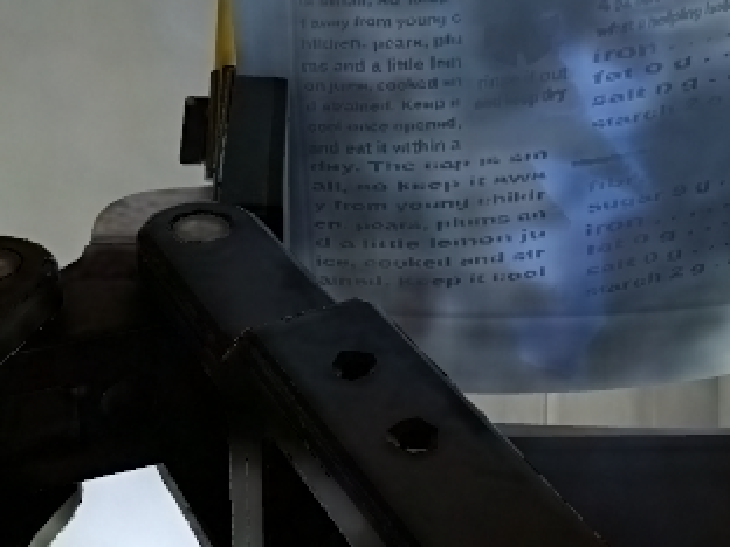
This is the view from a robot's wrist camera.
farther item, the spot at (141, 284) vs the spot at (696, 293)	The spot at (696, 293).
farther item, the spot at (574, 204) vs the spot at (90, 316)	The spot at (574, 204).
farther item, the spot at (218, 312) vs the spot at (434, 447)	The spot at (218, 312).
